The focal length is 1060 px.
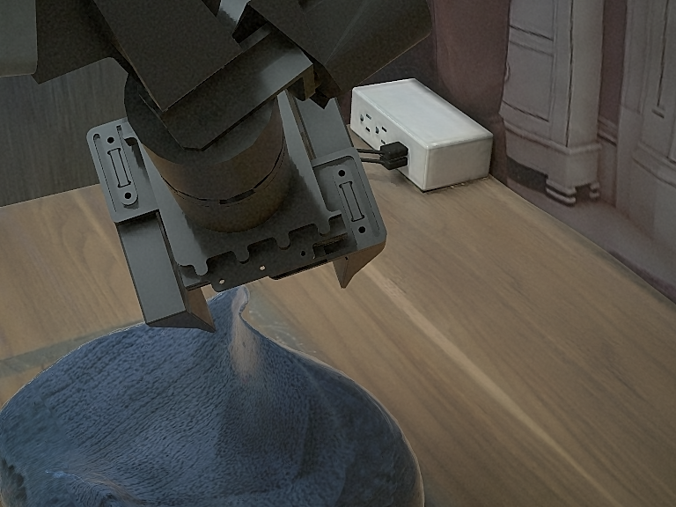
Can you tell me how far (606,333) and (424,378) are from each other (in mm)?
145

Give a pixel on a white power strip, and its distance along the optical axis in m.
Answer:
(451, 158), 0.932 m

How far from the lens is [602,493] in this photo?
0.64m

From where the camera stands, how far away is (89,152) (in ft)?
7.27

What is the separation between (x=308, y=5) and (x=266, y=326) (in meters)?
0.41

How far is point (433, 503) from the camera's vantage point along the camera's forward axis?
632 millimetres

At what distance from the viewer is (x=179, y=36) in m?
0.35

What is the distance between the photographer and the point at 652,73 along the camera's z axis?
0.76m

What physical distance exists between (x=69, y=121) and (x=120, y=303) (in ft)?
4.74

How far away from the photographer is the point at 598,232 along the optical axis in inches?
34.09

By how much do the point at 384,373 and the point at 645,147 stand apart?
0.26m

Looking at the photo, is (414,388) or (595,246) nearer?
(414,388)

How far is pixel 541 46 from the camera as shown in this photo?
0.85 metres

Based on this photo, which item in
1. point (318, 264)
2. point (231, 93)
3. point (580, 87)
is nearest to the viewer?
point (231, 93)

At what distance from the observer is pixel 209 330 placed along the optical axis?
57.4 centimetres

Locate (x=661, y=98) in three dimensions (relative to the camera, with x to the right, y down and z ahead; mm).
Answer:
(229, -110, 754)

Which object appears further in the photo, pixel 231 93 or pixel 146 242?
pixel 146 242

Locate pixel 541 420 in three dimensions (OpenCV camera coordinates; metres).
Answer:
(0.133, 0.109, 0.694)
